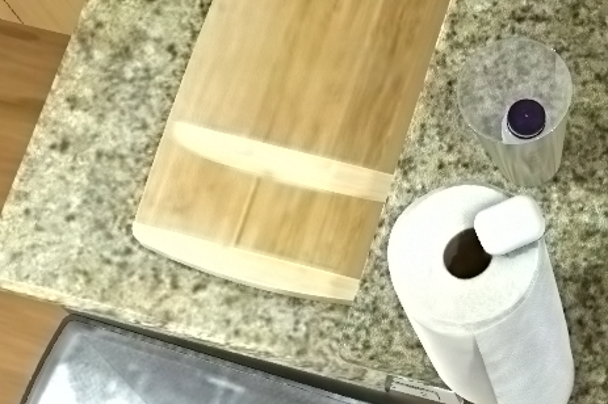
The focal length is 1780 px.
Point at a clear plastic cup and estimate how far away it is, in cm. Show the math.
Location: (532, 71)
Edges: (479, 139), (571, 75)
Apparent span = √((571 − 479)² + (139 − 75)²) = 112 px
Actual span ≈ 11.0 cm
Distance from the camera = focal length × actual span ÷ apparent span = 1780 × 11.0 ÷ 112 = 174.8 cm
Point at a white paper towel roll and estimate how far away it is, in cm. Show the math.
Location: (510, 336)
Edges: (422, 344), (555, 278)
Apparent span = √((555 − 422)² + (344 − 278)²) = 148 px
Actual span ≈ 13.5 cm
Distance from the camera = focal length × actual span ÷ apparent span = 1780 × 13.5 ÷ 148 = 162.4 cm
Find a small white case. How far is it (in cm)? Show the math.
Location: (498, 238)
Edges: (478, 238), (540, 211)
Apparent span = √((540 − 478)² + (238 − 211)²) = 68 px
Actual span ≈ 6.0 cm
Distance from the camera = focal length × actual span ÷ apparent span = 1780 × 6.0 ÷ 68 = 157.1 cm
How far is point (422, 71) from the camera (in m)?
2.052
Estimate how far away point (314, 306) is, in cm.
199.0
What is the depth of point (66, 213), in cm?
205.8
